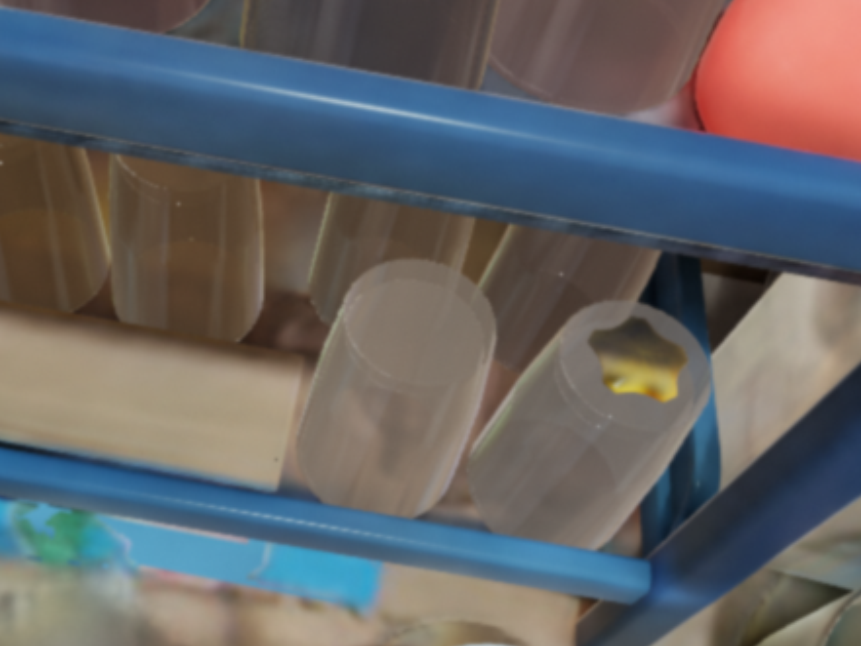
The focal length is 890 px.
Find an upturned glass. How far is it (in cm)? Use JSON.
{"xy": [418, 369], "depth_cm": 30.3}
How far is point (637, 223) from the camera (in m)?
0.202
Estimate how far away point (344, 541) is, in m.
0.359
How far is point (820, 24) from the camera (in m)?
0.203
